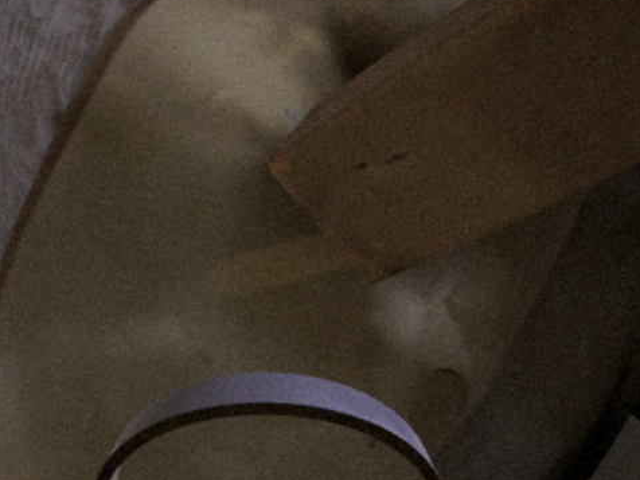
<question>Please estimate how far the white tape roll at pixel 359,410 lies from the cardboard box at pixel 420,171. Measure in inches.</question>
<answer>3.3in</answer>
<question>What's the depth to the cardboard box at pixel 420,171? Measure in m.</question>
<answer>0.133m</answer>
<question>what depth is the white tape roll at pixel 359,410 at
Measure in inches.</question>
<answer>2.9in</answer>
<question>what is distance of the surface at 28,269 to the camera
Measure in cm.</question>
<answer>20.1cm</answer>
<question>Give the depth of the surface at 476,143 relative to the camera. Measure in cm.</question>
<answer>12.2cm</answer>
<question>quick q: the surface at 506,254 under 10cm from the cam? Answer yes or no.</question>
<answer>no</answer>
